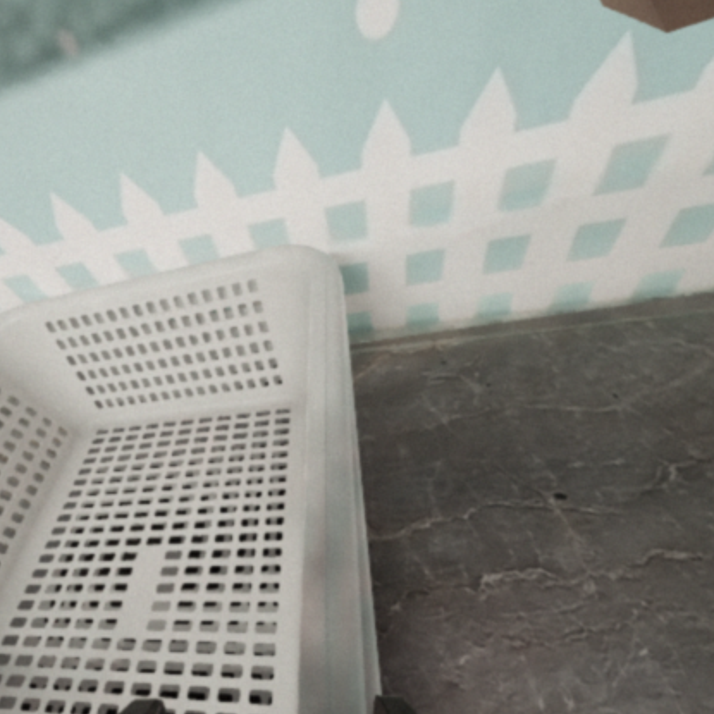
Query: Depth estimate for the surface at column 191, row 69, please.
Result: ~229 millimeters
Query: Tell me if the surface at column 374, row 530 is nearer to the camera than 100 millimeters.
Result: no
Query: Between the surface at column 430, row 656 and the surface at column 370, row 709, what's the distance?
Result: ~111 millimeters
